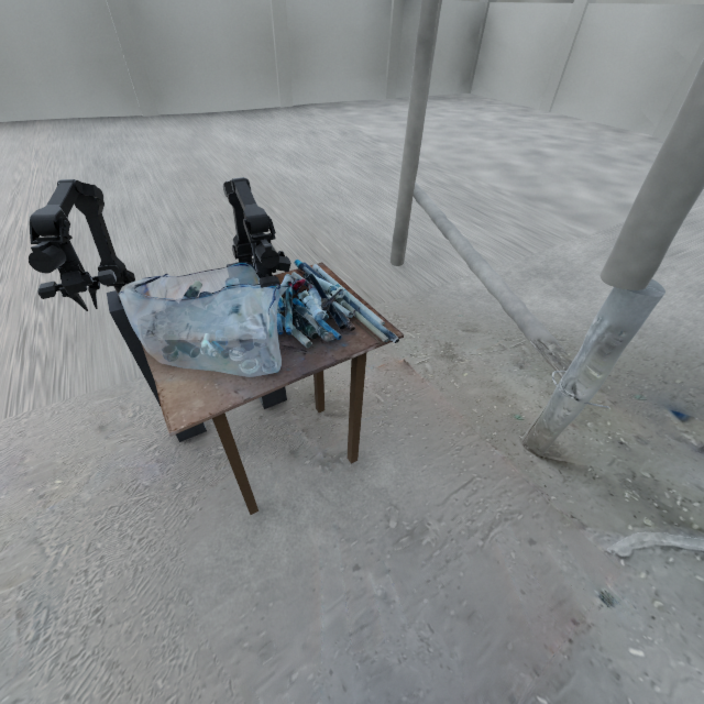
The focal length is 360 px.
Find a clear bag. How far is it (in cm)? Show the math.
Pixel: (211, 322)
Endpoints: (124, 309), (276, 322)
Span in the image = √((276 - 124)² + (322 - 309)²) = 153 px
True span ≈ 45.6 cm
Distance from the camera = focal length × true span / span in the image = 360 × 45.6 / 153 = 107.3 cm
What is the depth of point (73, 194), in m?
1.03
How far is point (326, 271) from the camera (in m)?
1.54
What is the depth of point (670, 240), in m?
1.06
